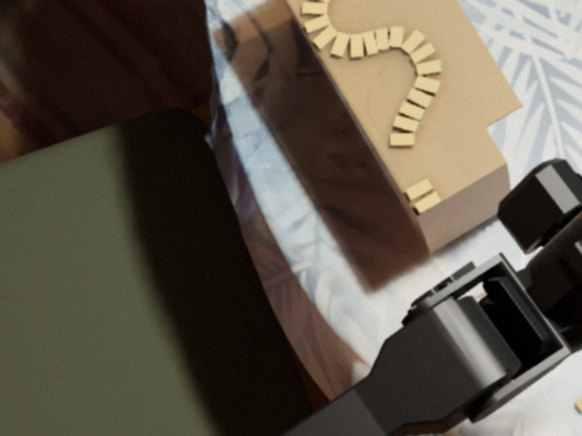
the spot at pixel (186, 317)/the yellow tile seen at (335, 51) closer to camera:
The yellow tile seen at (335, 51).
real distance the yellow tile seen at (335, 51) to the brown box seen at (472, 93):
0.1 m.
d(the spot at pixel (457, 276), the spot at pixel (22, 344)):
0.8 m.
